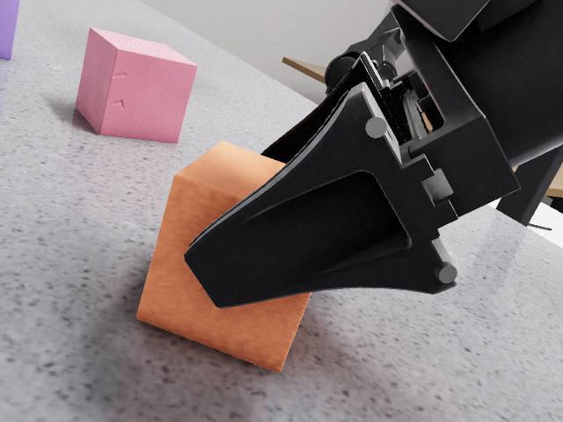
### I need to know which is nearer the camera, the pink block at x=138, y=88 or the surface at x=436, y=277.
The surface at x=436, y=277

### I need to know which is nearer the camera, the surface at x=68, y=212 or the surface at x=122, y=2.
The surface at x=68, y=212

### I need to know which is nearer the camera, the surface at x=127, y=252 or the surface at x=437, y=273.
The surface at x=437, y=273

### In this picture, how far from the camera is the surface at x=480, y=400? A rough figure will do.
9 inches

### Check whether the distance from the camera to the surface at x=111, y=307 is below 6 inches.
No

### For the log: distance between the surface at x=127, y=252 and the pink block at x=138, y=88? A rough figure will do.
7 inches

